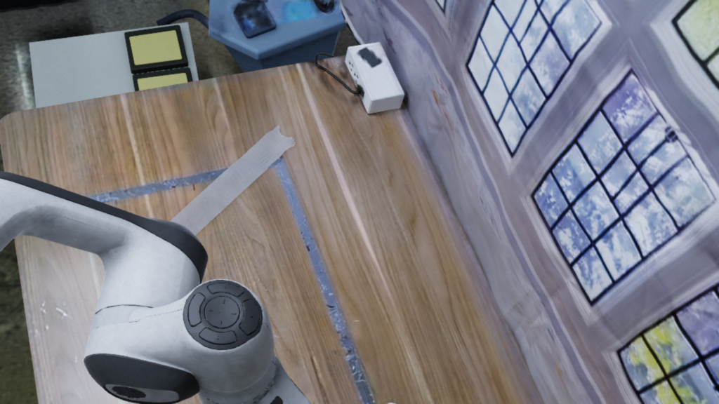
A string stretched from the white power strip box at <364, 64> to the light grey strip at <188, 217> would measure forty-six centimetres.
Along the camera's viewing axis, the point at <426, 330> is one hundred twenty-three centimetres out.
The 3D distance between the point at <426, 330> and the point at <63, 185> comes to sixty-seven centimetres.
